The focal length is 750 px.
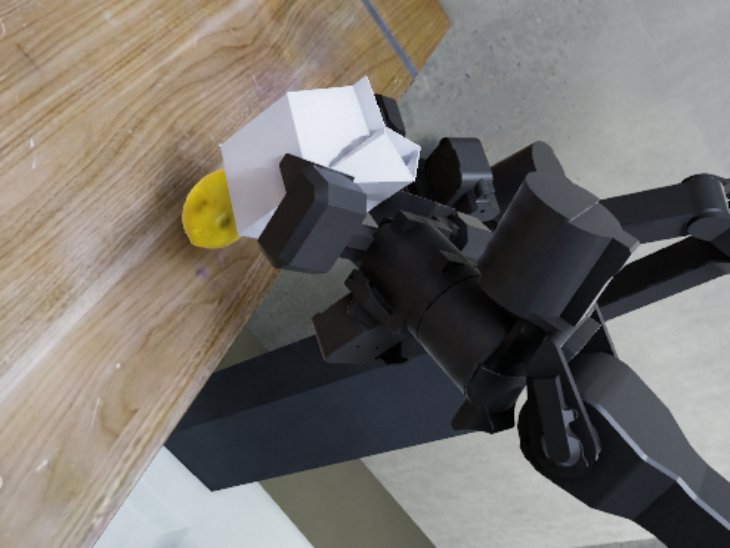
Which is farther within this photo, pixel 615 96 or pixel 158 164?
pixel 615 96

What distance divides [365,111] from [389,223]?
0.309 ft

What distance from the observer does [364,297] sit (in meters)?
0.466

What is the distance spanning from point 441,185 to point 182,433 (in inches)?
29.58

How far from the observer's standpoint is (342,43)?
0.946 m

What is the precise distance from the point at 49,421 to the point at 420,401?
549mm

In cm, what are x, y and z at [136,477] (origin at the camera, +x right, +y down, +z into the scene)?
(-16.4, 14.7, 53.5)

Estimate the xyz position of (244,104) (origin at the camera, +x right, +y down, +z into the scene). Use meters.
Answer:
(-0.123, -0.174, 0.760)

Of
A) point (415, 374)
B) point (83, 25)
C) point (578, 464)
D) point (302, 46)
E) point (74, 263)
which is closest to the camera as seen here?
point (578, 464)

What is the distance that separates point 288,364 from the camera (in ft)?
3.727

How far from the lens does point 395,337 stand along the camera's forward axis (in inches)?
19.66

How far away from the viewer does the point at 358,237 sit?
457mm

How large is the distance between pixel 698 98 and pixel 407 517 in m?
1.384

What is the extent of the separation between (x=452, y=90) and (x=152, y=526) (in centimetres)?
89.2

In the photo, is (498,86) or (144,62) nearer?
(144,62)

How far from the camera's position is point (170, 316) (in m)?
0.603

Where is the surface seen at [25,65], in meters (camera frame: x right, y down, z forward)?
(-0.263, -0.162, 0.574)

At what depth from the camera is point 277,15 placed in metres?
0.856

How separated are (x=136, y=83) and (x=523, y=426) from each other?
17.93 inches

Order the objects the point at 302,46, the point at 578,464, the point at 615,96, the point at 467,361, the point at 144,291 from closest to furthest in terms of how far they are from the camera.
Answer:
1. the point at 578,464
2. the point at 467,361
3. the point at 144,291
4. the point at 302,46
5. the point at 615,96

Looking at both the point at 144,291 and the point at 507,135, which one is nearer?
the point at 144,291

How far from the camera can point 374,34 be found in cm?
101.9

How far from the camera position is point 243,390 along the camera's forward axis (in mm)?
1165
